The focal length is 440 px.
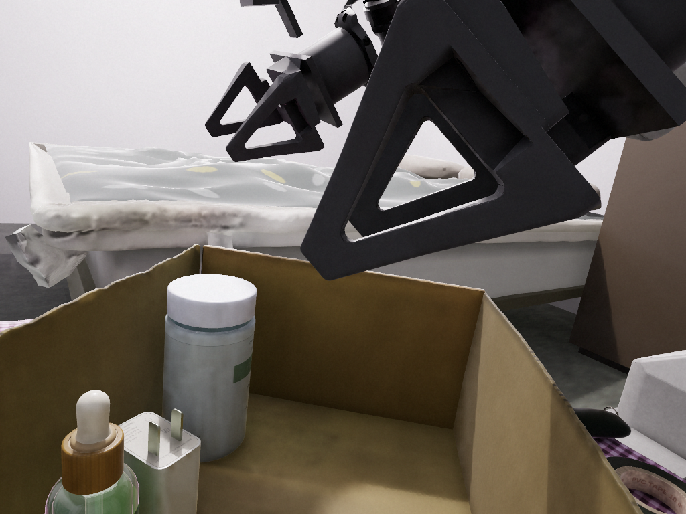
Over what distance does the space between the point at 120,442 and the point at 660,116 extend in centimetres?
19.2

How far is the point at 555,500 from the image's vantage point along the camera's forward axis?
15.7 centimetres

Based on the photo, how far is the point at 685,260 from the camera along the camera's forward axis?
4.430 ft

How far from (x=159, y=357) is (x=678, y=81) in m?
0.28

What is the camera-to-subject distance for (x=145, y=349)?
255 millimetres

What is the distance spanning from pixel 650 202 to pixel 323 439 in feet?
5.09

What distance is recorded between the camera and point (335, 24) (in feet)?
1.38

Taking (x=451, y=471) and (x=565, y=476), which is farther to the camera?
(x=451, y=471)

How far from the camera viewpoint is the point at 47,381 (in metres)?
0.18

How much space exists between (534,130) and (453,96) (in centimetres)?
2.3

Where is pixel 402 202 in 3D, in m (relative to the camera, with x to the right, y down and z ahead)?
(0.180, -0.164, 1.311)

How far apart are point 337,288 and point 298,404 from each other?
94 mm

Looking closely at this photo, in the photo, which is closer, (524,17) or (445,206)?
(524,17)

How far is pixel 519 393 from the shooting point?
21.0 cm

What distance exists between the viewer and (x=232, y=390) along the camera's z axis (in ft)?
0.81

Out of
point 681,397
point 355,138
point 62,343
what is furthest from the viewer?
point 681,397

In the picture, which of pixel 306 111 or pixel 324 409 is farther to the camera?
pixel 306 111

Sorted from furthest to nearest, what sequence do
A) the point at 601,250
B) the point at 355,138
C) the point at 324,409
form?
1. the point at 601,250
2. the point at 324,409
3. the point at 355,138

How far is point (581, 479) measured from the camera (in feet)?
0.47

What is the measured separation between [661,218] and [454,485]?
1.51 metres

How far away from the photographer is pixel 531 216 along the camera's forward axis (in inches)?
4.19

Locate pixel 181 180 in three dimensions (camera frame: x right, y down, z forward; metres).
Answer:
(-0.367, -0.175, 0.993)

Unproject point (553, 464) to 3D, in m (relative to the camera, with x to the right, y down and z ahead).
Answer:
(0.079, 0.078, 0.164)
